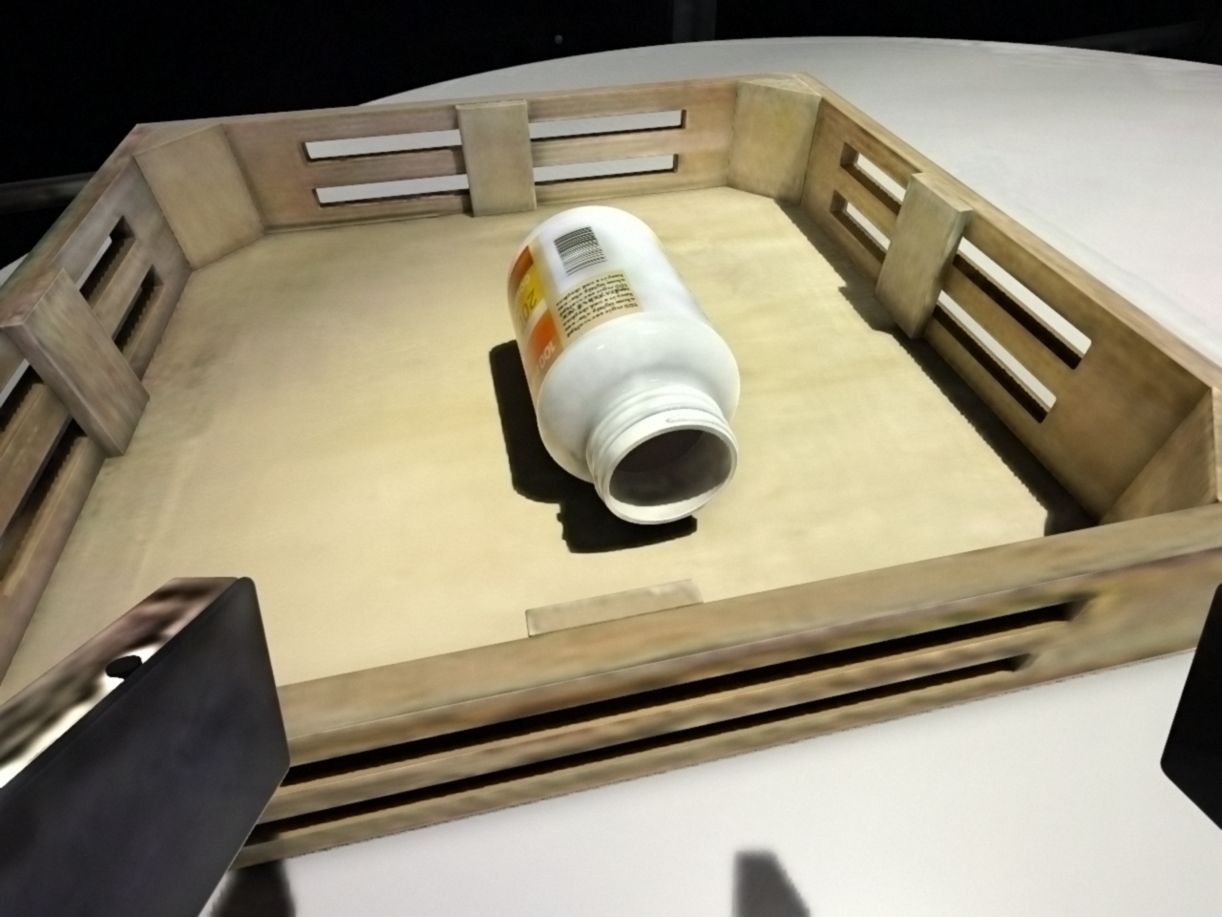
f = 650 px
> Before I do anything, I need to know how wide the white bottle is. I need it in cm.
5.2
